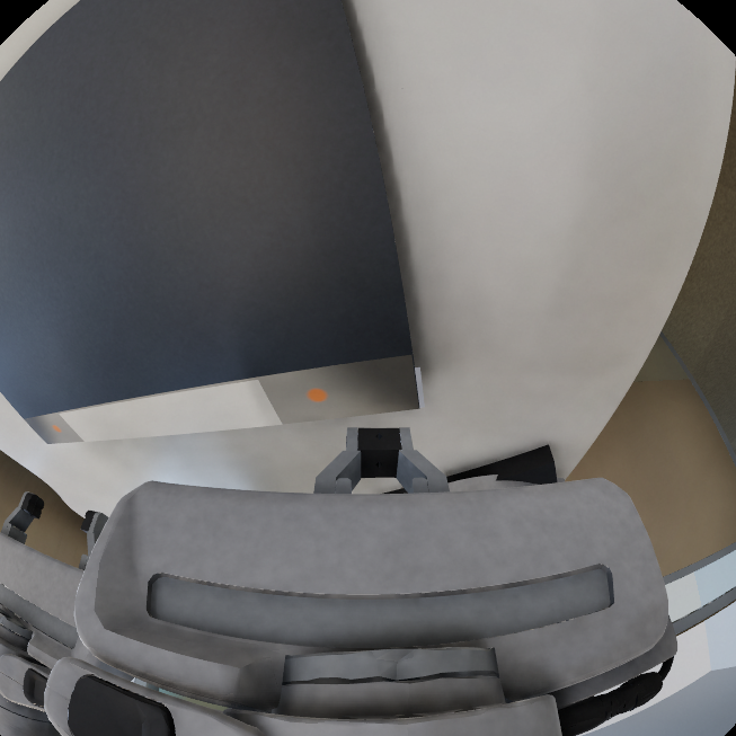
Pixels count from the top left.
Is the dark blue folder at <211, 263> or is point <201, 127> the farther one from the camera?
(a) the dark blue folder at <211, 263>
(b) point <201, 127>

a

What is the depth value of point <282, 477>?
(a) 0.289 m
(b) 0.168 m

a

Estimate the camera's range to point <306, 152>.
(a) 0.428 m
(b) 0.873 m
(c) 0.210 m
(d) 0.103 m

d

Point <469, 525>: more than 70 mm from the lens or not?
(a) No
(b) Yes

b

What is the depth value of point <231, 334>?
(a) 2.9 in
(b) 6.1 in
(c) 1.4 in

b

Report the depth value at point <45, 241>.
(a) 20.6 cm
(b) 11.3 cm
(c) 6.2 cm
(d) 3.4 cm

b

